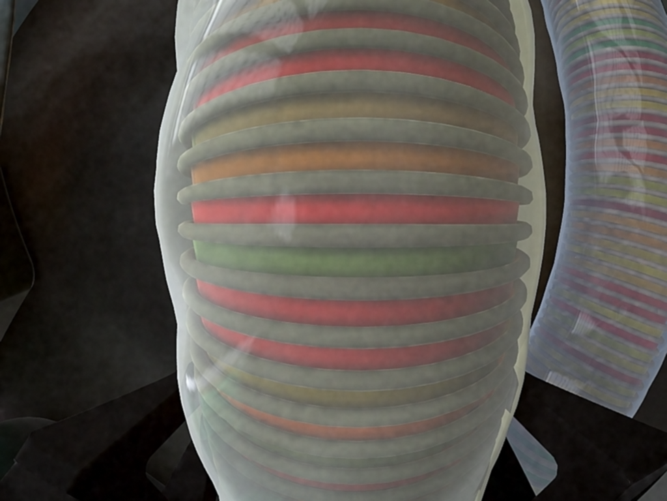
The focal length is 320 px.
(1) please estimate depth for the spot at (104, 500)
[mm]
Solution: The spot at (104, 500) sits about 34 mm away.
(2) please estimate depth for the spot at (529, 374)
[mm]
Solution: The spot at (529, 374) sits about 70 mm away.
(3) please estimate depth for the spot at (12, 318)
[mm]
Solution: The spot at (12, 318) sits about 199 mm away.
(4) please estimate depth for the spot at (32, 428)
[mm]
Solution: The spot at (32, 428) sits about 171 mm away.
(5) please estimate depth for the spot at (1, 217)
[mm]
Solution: The spot at (1, 217) sits about 174 mm away.
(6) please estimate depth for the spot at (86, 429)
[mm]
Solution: The spot at (86, 429) sits about 42 mm away.
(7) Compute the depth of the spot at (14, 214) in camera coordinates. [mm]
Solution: It's 195 mm away.
